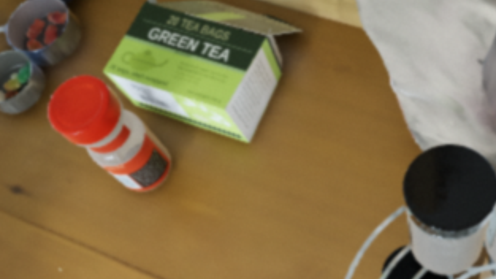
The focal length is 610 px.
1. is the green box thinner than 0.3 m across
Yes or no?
yes
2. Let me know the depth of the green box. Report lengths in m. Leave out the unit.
0.559
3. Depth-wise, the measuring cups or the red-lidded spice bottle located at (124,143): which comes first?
red-lidded spice bottle
